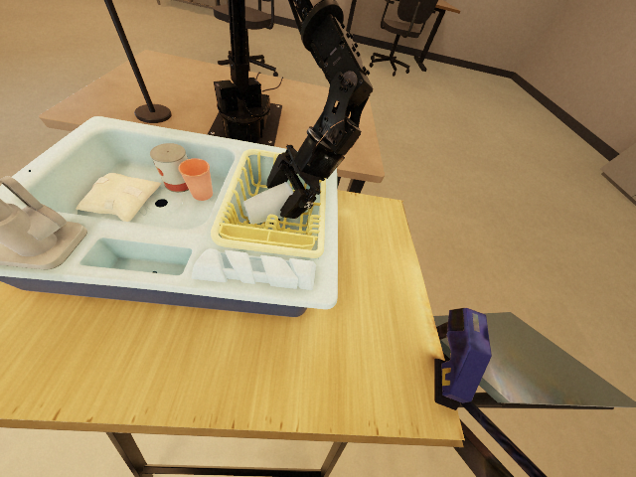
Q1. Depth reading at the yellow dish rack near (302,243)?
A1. 29 centimeters

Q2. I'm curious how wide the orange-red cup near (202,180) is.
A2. 4 centimeters

